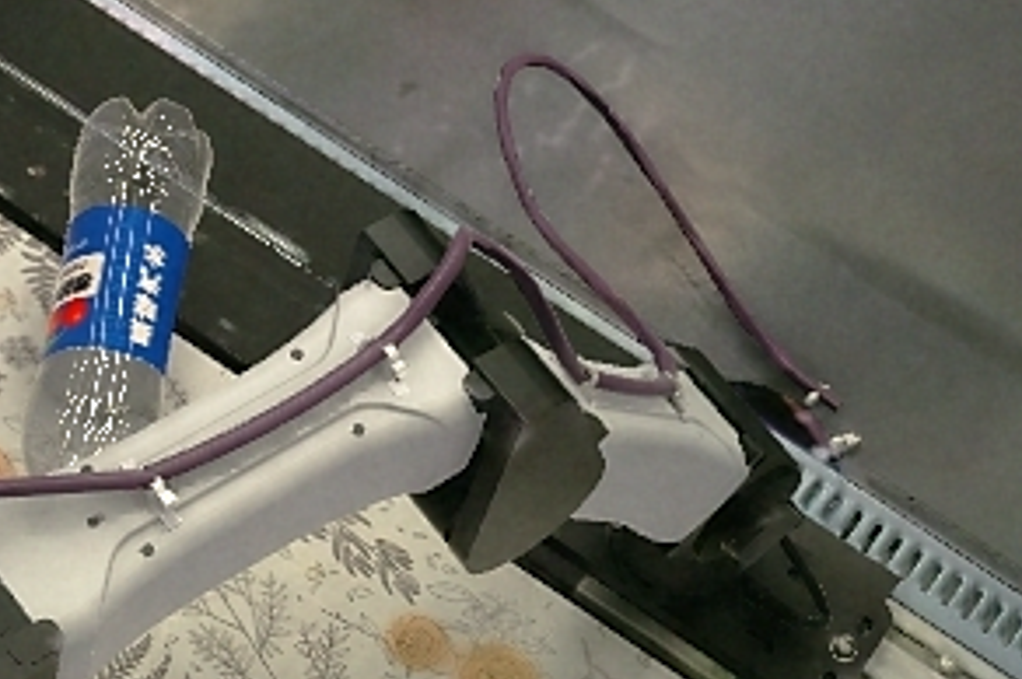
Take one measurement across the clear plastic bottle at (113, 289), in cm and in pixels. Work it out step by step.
True size: about 5.5 cm
Edge pixels: (60, 279), (177, 302)
Size in pixels = sqrt((177 - 60)^2 + (302 - 279)^2) = 119 px
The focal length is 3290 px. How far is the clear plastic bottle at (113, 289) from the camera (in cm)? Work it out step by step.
Distance from the camera = focal length * true size / size in pixels = 3290 * 5.5 / 119 = 152.1 cm
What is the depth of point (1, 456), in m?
1.522
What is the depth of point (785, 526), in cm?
141.6
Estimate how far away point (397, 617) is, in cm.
150.0
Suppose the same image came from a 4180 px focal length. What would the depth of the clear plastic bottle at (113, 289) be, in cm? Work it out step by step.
Distance from the camera = focal length * true size / size in pixels = 4180 * 5.5 / 119 = 193.2 cm
